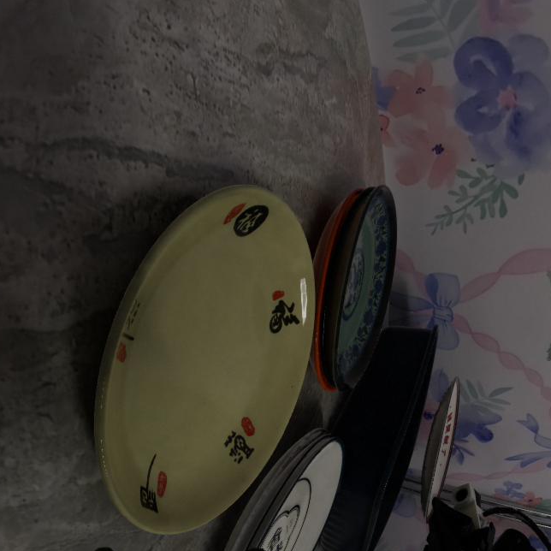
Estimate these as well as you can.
Depth-wise, which is further back, the spot at pixel x=322, y=299 or the white plate seen at x=448, y=400?
the white plate seen at x=448, y=400

Give me the range from the camera to the spot at pixel x=138, y=547. I need it in metres.
0.151 m

If I'm looking through this camera, how far away is the yellow plate seen at x=238, y=344, in metres?
0.191 m

Note to self: check how much farther the spot at pixel x=403, y=364 is from the camera than the blue patterned plate seen at x=369, y=251. I need it in metres.
0.088 m

the spot at pixel x=136, y=394 further than 0.3 m from cam
Yes or no?
no

